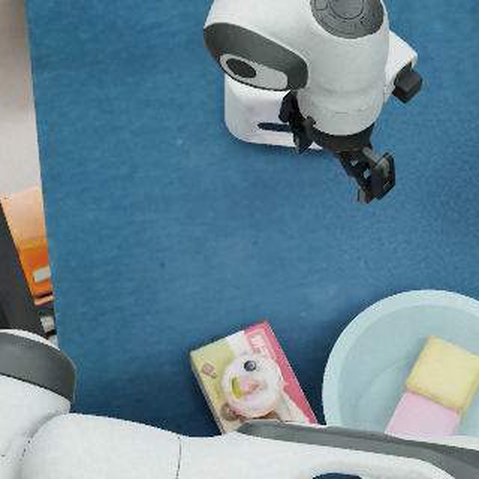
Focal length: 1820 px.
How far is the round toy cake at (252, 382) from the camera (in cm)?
207.6
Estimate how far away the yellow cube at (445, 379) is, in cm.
219.5
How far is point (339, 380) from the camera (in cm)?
206.3
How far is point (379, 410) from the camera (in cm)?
214.3
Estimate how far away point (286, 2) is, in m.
1.717
